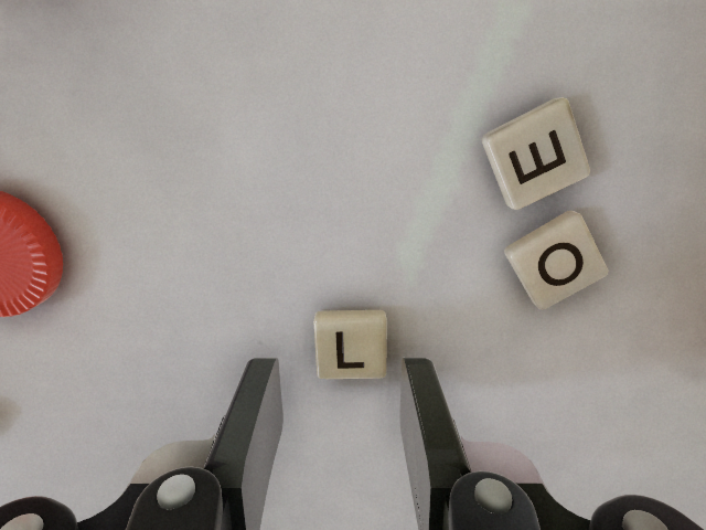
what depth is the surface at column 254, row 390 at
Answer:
88 millimetres
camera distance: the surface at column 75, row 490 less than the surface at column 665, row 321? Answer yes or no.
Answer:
no
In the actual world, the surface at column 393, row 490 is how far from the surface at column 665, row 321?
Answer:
95 millimetres
